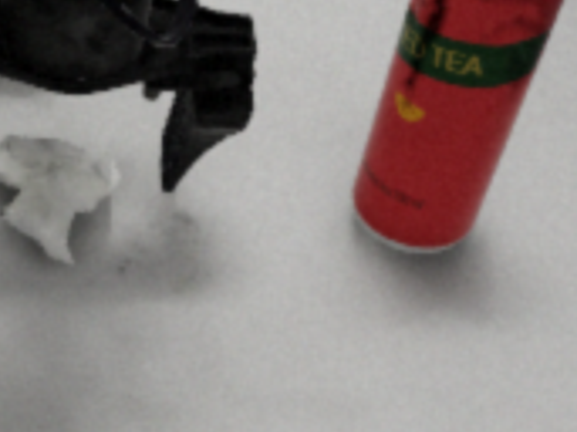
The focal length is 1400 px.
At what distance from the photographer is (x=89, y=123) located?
2.175 feet

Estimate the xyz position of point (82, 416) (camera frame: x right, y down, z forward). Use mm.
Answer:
(-79, 77, 532)

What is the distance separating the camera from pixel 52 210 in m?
0.584

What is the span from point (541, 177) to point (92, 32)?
0.897 ft

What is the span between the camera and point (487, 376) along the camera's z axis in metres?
0.590

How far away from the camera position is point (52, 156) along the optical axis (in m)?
0.618

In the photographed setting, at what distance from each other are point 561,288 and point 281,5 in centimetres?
22.9

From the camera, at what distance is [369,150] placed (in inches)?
24.48

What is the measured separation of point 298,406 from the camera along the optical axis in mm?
558

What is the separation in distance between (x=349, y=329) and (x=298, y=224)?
0.211 feet

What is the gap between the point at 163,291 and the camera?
0.590 metres

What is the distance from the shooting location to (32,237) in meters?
0.598

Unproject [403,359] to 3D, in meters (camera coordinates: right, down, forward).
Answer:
(0.046, 0.059, 0.588)

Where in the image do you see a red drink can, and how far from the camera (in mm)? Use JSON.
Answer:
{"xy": [443, 167], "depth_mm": 599}
